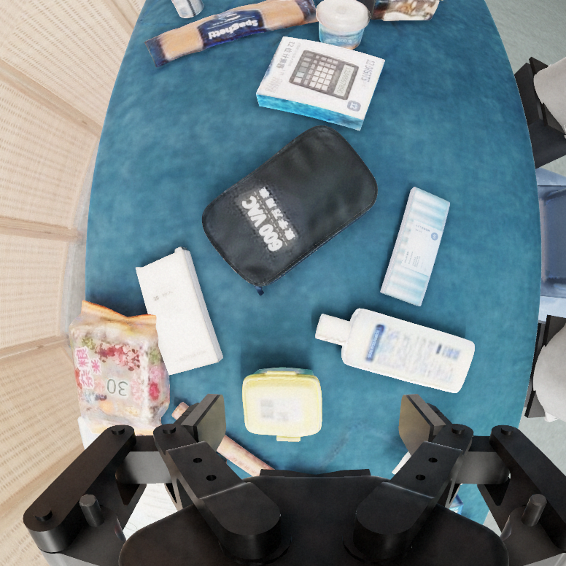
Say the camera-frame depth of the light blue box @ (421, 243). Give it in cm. 35.0 centimeters
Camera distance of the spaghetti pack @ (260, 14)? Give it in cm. 36.1 centimeters
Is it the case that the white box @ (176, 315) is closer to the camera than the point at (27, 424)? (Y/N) Y
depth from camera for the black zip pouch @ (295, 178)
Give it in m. 0.336 meters
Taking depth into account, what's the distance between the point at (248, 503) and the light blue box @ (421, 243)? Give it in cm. 36.3 centimeters
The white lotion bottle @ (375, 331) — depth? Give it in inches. 13.3 inches
